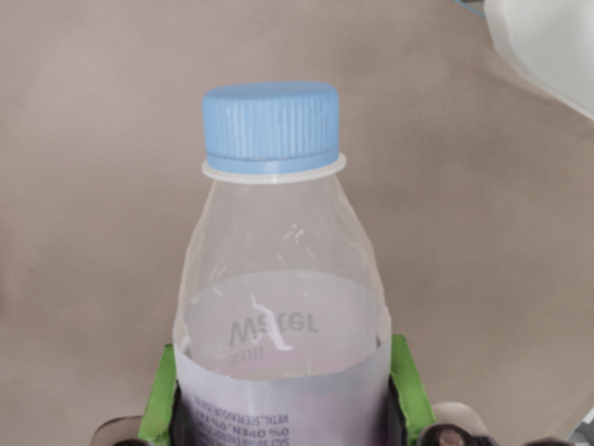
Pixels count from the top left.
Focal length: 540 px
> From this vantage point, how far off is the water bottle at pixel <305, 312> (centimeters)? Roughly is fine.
11 cm.
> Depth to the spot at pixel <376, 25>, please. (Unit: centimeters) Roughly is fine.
22 cm.
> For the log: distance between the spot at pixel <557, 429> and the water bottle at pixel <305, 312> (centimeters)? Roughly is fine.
26 cm.
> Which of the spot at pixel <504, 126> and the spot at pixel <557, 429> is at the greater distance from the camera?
The spot at pixel <557, 429>.
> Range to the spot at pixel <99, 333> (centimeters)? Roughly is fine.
27 cm.
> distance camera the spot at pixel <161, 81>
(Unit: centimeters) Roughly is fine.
22 cm.
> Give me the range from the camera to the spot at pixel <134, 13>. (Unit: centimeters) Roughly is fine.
21 cm.
